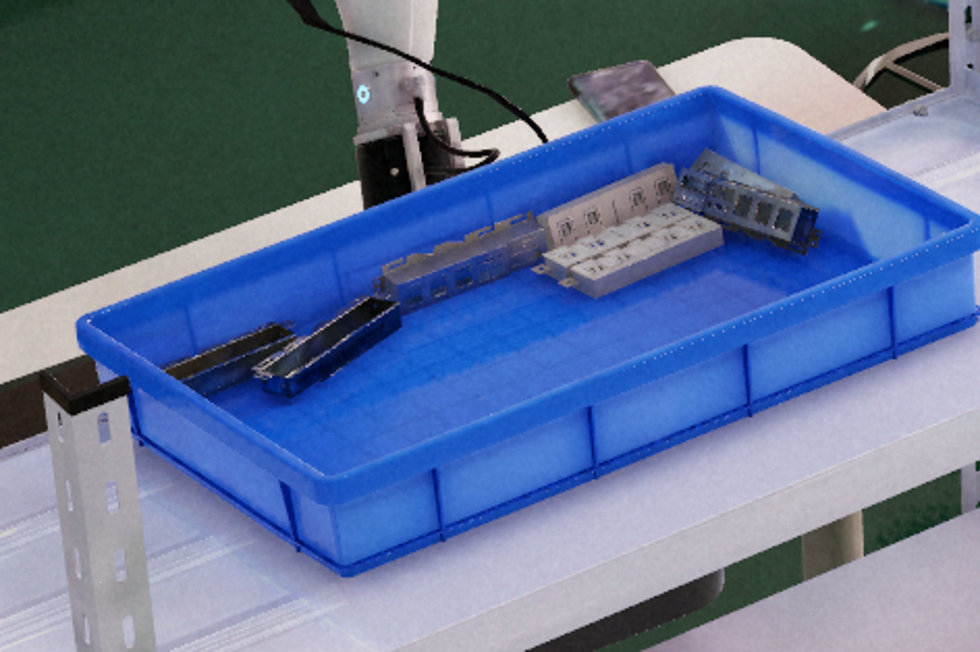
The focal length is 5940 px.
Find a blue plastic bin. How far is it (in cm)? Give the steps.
Pixel: (424, 476)
Opposite edges: (170, 463), (919, 182)
Span in pixels = √((919 − 170)² + (463 − 182)²) = 800 px
True span ≈ 55.8 cm
Distance = focal length × true span ÷ span in pixels = 5940 × 55.8 ÷ 800 = 414.3 cm
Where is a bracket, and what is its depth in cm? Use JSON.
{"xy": [441, 262], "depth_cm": 419.0}
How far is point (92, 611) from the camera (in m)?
3.535
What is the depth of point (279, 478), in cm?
385.2
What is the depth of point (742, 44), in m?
5.089
